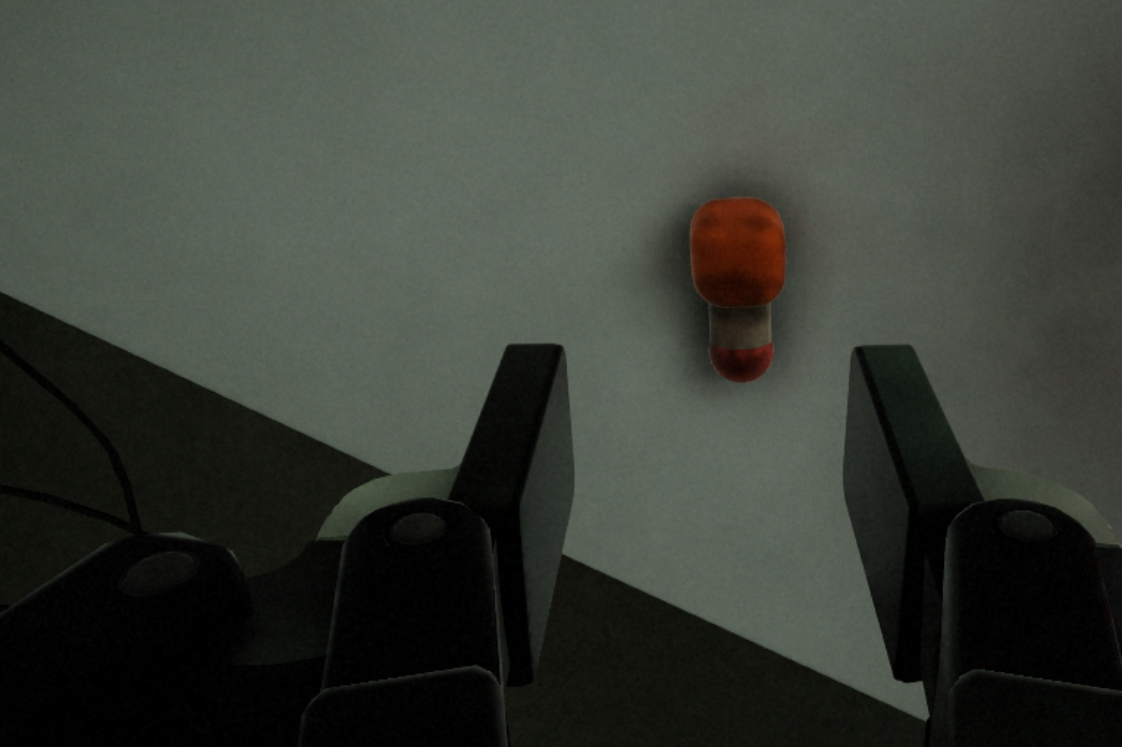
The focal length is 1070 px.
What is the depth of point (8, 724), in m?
0.068
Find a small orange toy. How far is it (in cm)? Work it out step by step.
Position in the image: (724, 226)
Edge pixels: (696, 289), (782, 289)
Size in pixels = 782 - 696 = 86 px
Real size ≈ 1.5 cm
Depth = focal length * real size / size in pixels = 1070 * 1.5 / 86 = 18.7 cm
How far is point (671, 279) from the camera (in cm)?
20.4
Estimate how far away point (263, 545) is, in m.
1.215
